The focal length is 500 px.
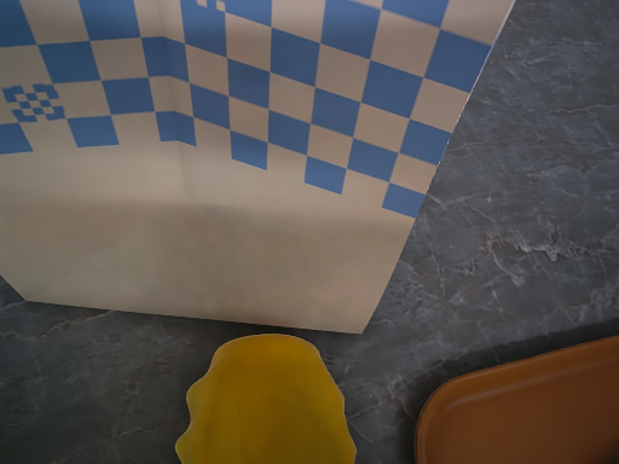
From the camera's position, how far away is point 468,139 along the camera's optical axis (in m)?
0.282

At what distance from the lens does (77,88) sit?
12.8 cm

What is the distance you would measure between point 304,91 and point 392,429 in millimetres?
149

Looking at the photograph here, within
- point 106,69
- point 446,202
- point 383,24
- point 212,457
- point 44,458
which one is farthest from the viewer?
point 446,202

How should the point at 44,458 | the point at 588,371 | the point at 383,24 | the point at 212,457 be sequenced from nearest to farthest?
1. the point at 383,24
2. the point at 212,457
3. the point at 44,458
4. the point at 588,371

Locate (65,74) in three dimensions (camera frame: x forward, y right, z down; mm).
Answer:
(123, -60, -39)

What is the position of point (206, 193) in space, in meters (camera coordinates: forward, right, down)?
(0.165, -0.034, -0.013)

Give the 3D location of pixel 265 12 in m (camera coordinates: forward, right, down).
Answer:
(0.105, -0.009, -0.046)

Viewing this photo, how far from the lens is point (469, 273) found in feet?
0.794

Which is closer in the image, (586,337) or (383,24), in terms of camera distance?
(383,24)

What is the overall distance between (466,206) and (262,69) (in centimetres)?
17.2

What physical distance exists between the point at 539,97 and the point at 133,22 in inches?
10.19

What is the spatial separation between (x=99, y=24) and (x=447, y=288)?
0.183 metres

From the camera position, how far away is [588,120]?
0.968 feet

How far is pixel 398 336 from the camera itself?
22.5cm

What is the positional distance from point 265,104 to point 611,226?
218mm

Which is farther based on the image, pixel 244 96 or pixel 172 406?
pixel 172 406

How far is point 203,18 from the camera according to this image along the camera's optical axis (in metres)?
0.113

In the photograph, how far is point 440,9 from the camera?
0.291 ft

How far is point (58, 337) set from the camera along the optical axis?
0.701 feet

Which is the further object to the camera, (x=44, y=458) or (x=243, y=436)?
(x=44, y=458)

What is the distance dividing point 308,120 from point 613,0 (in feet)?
1.110

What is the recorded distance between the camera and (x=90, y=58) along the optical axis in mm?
122
